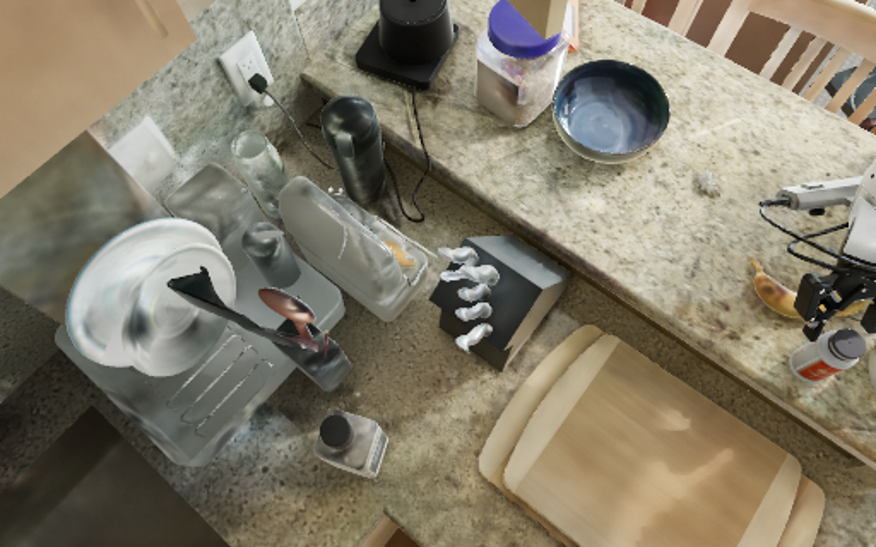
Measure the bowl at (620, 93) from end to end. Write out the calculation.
True size: about 18.5 cm
Opposite edges: (553, 111), (670, 111)
Apparent size = 670 - 553 = 117 px
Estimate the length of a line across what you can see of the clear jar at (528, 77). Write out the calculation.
True size: about 14.1 cm
Opposite edges: (475, 76), (560, 78)
Apparent size = sqrt((560 - 475)^2 + (78 - 76)^2) = 85 px
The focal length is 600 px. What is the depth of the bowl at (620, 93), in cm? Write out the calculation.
Depth = focal length * true size / apparent size = 600 * 18.5 / 117 = 94.9 cm
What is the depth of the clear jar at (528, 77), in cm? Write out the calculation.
Depth = focal length * true size / apparent size = 600 * 14.1 / 85 = 99.5 cm
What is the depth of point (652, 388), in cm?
93.1
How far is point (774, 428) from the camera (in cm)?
93.1
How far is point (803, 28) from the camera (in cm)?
108.5
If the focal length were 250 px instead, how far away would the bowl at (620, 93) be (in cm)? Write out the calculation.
Depth = focal length * true size / apparent size = 250 * 18.5 / 117 = 39.5 cm
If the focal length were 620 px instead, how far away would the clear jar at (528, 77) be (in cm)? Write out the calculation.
Depth = focal length * true size / apparent size = 620 * 14.1 / 85 = 102.8 cm
